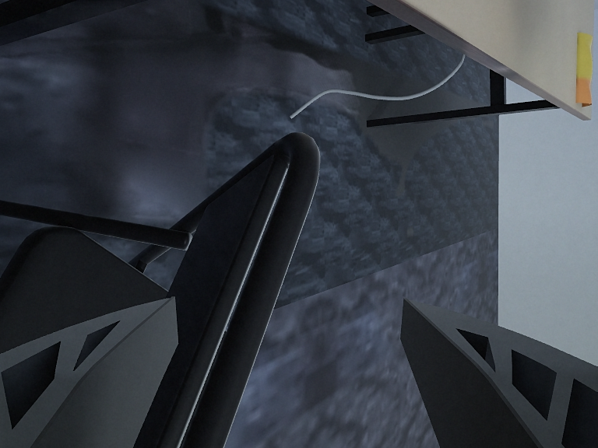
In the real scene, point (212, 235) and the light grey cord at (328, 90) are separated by 73.3 cm, point to point.
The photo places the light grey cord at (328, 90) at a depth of 104.9 cm.
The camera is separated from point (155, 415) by 28.6 cm.
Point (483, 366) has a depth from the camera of 8.1 cm.
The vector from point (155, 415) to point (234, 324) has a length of 8.4 cm.
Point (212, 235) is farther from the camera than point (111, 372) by 29.1 cm.
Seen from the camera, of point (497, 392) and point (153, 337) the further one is point (153, 337).
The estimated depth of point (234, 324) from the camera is 24.5 cm.
